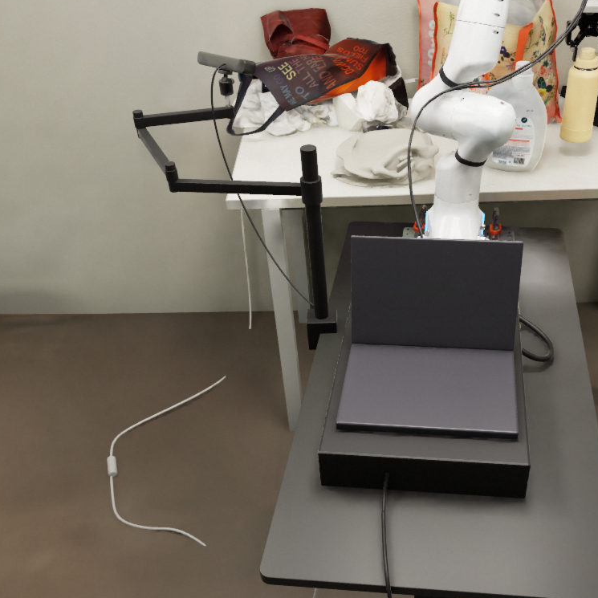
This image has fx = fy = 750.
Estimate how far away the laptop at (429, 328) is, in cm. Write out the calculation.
Physical size ≈ 37.8 cm
Endpoints: (426, 434), (433, 238)
Apparent size = √((433 - 426)² + (434 - 238)²) = 196 px
Depth = focal length · physical size / apparent size = 750 · 37.8 / 196 = 144.6 cm
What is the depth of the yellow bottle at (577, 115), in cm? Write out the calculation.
Physical size ≈ 21.0 cm
Endpoints: (574, 142), (585, 69)
Apparent size = √((585 - 574)² + (142 - 69)²) = 74 px
Depth = focal length · physical size / apparent size = 750 · 21.0 / 74 = 212.8 cm
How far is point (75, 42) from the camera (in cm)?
259.2
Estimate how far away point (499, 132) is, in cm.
166.4
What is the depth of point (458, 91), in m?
1.697
